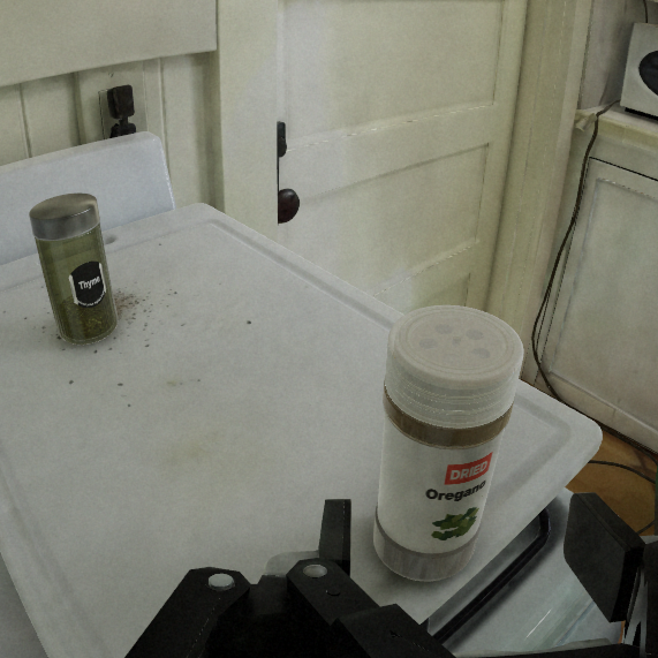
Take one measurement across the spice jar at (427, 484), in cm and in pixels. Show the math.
Real size ≈ 4.0 cm
Edges: (380, 477), (487, 494)
Apparent size = √((487 - 380)² + (494 - 477)²) = 108 px
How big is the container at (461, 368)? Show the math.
Real size ≈ 4.1 cm
Edges: (386, 360), (519, 372)
Apparent size = √((519 - 386)² + (372 - 360)²) = 134 px
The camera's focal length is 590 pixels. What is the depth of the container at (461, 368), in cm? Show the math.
Depth = focal length · real size / apparent size = 590 · 4.1 / 134 = 18.1 cm
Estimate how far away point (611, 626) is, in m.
0.298
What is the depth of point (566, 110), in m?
1.339
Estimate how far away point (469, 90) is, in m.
1.244
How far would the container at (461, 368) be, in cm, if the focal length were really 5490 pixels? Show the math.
Depth = focal length · real size / apparent size = 5490 · 4.1 / 134 = 168.0 cm
